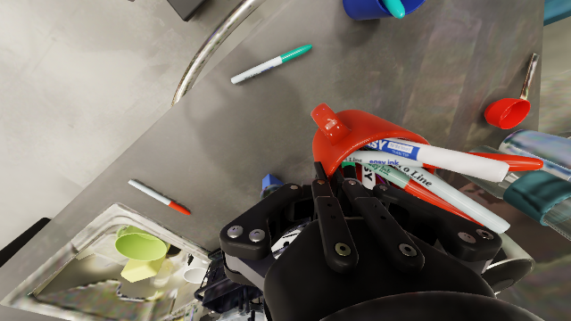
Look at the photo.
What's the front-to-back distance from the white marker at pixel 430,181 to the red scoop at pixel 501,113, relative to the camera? The red scoop at pixel 501,113 sits 22.7 cm further back.
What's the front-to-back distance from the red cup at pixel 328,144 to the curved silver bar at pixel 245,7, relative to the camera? The curved silver bar at pixel 245,7 sits 18.8 cm further back.
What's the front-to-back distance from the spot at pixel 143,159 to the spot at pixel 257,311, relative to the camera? The spot at pixel 257,311 sits 9.3 cm further back.
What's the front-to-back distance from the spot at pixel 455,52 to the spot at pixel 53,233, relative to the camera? The spot at pixel 53,233 sits 10.2 cm further back.
